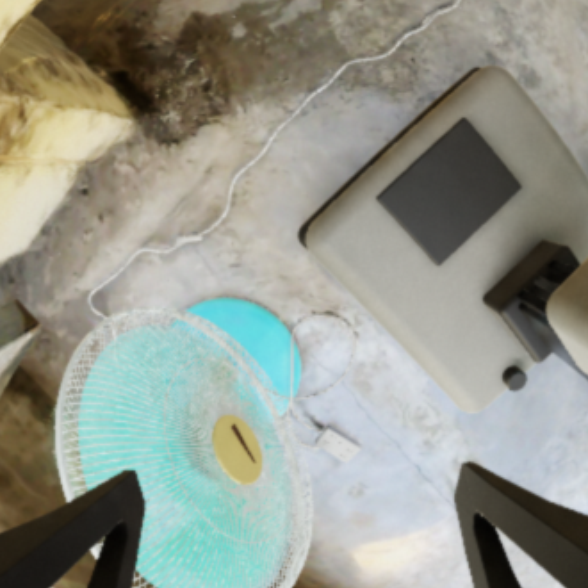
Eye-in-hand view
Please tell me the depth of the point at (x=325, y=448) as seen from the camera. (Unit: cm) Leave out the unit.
96.9
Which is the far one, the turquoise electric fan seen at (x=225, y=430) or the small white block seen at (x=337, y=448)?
small white block
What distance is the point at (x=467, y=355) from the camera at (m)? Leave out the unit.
0.709
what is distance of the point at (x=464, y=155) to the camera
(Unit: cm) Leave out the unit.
62.7
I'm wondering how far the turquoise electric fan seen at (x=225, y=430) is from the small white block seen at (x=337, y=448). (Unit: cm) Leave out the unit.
52.8
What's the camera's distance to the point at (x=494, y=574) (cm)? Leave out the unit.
8.2
